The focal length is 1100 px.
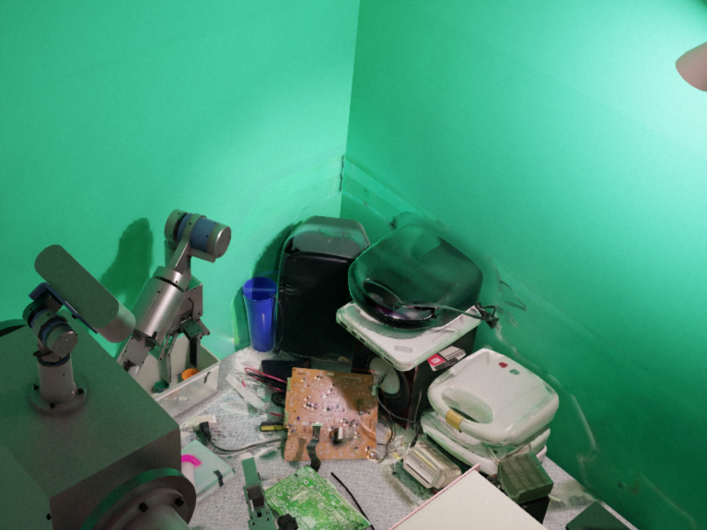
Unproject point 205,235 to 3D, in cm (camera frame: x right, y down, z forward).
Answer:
(-25.3, -5.1, 188.6)

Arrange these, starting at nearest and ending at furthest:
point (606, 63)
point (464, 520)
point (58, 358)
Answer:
point (58, 358) → point (464, 520) → point (606, 63)

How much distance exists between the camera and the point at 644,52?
167.2cm

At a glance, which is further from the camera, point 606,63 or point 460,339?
point 460,339

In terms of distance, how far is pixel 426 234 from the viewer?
2145mm

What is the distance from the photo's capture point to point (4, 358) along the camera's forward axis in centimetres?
141.0

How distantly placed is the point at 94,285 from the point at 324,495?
0.899 metres

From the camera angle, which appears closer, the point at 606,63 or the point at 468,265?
the point at 606,63

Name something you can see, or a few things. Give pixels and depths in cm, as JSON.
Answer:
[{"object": "blue plastic cup", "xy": [263, 296], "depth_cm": 233.1}, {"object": "black sandwich maker", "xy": [409, 256], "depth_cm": 209.5}, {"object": "white sandwich maker", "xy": [501, 407], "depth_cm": 203.5}, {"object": "heat sink", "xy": [522, 482], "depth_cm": 190.7}, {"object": "plastic module", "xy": [430, 474], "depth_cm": 205.7}]

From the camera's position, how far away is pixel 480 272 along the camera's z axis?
2088 millimetres

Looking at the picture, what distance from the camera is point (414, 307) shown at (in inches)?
79.76

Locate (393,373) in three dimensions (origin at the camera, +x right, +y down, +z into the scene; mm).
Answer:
(78, 211, 2153)

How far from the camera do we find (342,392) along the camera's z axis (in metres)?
2.176

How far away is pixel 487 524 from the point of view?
1.619m

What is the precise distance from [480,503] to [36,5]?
980 millimetres

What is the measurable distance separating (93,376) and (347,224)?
94.2 centimetres

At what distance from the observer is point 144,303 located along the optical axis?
72.43 inches

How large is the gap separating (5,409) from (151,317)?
19.78 inches
